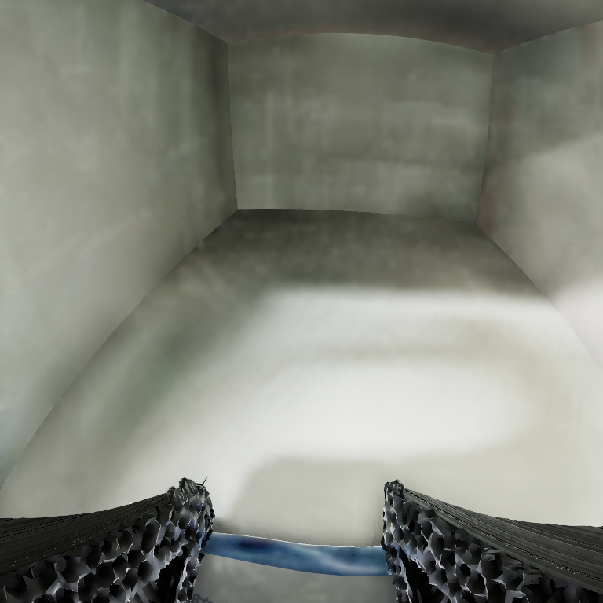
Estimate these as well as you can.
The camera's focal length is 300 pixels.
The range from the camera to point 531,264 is 19.4 cm.
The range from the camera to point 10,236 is 7.6 cm.
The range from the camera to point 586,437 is 7.8 cm.
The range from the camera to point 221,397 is 11.4 cm.
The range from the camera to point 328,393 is 11.6 cm.
